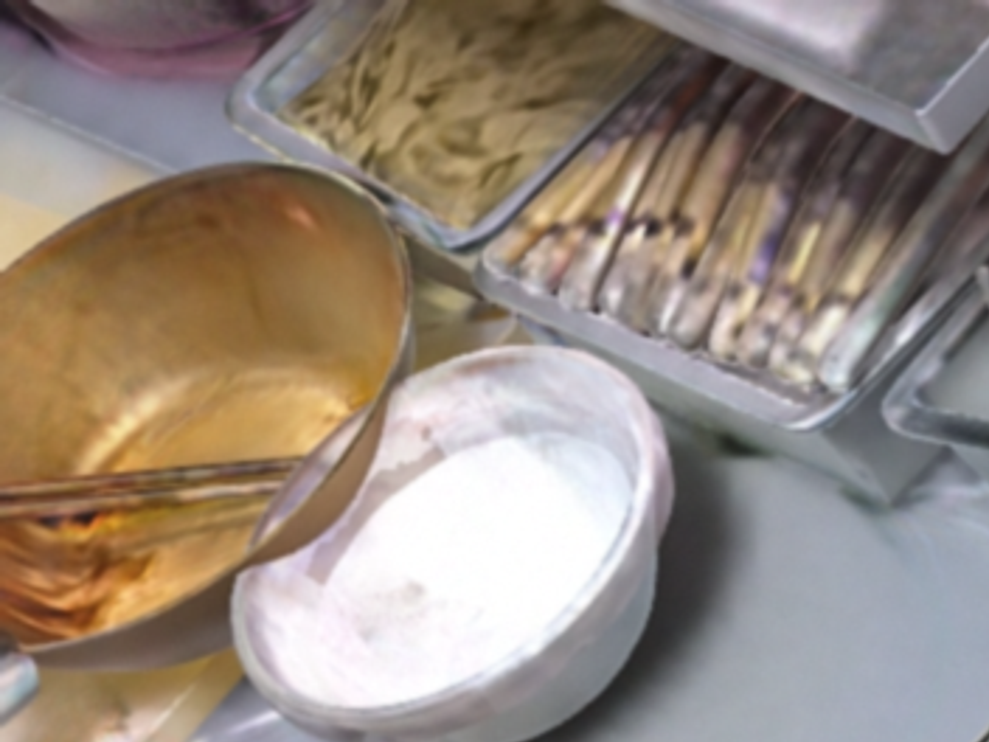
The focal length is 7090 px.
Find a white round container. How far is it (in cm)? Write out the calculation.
Pixel: (391, 625)
Opposite edges: (313, 735), (615, 368)
Size in the image = √((615 - 313)² + (735 - 368)²) = 475 px
Physical size ≈ 16.6 cm
Depth = focal length × physical size / size in the image = 7090 × 16.6 / 475 = 247.8 cm
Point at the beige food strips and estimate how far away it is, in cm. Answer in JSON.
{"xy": [445, 85], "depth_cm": 260.5}
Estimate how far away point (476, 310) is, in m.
2.591
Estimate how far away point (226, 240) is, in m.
2.611
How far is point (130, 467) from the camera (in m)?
2.618
